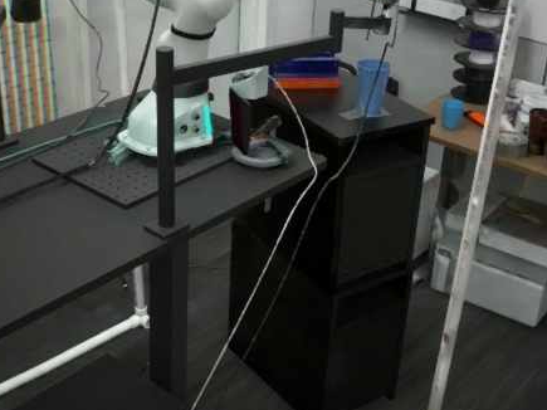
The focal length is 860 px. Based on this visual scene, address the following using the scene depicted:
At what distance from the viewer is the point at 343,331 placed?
8.027ft

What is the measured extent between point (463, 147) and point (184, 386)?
45.62 inches

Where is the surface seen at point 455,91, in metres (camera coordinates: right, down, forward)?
(0.677, -0.422, 3.176)

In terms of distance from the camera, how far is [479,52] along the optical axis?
119.44 inches

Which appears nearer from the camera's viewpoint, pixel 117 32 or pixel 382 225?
pixel 382 225

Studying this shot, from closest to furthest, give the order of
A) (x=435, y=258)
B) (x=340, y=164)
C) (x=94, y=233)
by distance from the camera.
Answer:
1. (x=94, y=233)
2. (x=340, y=164)
3. (x=435, y=258)

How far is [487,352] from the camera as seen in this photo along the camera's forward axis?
2976mm

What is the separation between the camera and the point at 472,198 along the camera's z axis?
194.1 cm

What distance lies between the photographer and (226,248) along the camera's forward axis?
11.510 ft

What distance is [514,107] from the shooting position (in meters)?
2.877

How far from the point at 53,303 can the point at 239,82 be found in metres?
0.697

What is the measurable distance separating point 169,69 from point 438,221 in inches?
79.74

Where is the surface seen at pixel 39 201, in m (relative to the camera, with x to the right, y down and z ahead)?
(-0.473, -0.006, 1.746)

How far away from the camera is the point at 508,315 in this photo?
3.149 metres

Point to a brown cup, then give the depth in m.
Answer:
(537, 133), 2.658 m

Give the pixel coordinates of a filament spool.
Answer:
(468, 72)

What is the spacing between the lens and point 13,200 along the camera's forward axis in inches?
68.66

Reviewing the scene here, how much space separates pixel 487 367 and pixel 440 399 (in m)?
0.732

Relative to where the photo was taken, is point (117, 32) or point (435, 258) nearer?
point (117, 32)

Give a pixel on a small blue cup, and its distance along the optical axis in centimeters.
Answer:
[448,115], 282.3 centimeters
